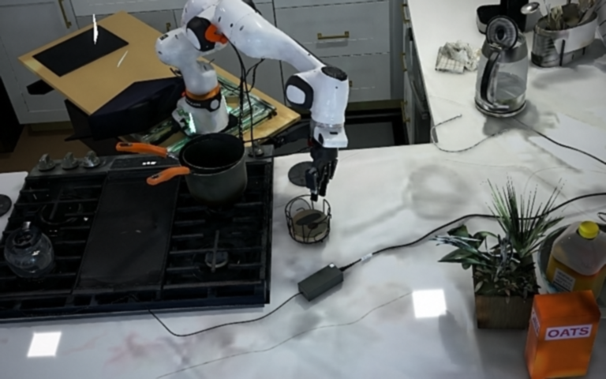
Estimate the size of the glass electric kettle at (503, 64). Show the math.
Real size ≈ 29.8 cm
Edges: (498, 112), (509, 18)
Apparent size = √((509 − 498)² + (112 − 18)²) = 95 px
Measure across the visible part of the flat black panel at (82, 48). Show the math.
Real size ≈ 33.5 cm
Edges: (45, 66), (114, 34)
Apparent size = √((114 − 45)² + (66 − 34)²) = 76 px
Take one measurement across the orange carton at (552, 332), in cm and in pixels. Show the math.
Real size ≈ 13.6 cm
Edges: (528, 329), (594, 339)
Apparent size = √((594 − 528)² + (339 − 329)²) = 67 px
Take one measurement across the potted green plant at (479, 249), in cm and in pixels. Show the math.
Real size ≈ 23.3 cm
Edges: (435, 235), (534, 268)
Apparent size = √((534 − 435)² + (268 − 235)²) = 104 px
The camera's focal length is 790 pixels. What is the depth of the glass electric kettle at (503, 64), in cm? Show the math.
Distance = focal length × real size / apparent size = 790 × 29.8 / 95 = 247.8 cm
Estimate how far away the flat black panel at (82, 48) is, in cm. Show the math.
Distance = focal length × real size / apparent size = 790 × 33.5 / 76 = 348.2 cm
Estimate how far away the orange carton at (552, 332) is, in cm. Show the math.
Distance = focal length × real size / apparent size = 790 × 13.6 / 67 = 160.4 cm
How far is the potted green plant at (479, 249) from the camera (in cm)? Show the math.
Distance = focal length × real size / apparent size = 790 × 23.3 / 104 = 177.0 cm
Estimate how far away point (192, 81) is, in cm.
263.8
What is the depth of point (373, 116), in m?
4.046
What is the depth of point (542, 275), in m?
1.866
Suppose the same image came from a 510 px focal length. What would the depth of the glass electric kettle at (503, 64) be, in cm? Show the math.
Distance = focal length × real size / apparent size = 510 × 29.8 / 95 = 160.0 cm
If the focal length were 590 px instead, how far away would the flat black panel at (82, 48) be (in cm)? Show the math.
Distance = focal length × real size / apparent size = 590 × 33.5 / 76 = 260.1 cm
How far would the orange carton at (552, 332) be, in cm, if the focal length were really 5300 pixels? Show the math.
Distance = focal length × real size / apparent size = 5300 × 13.6 / 67 = 1075.8 cm
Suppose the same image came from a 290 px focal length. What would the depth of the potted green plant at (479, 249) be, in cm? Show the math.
Distance = focal length × real size / apparent size = 290 × 23.3 / 104 = 65.0 cm
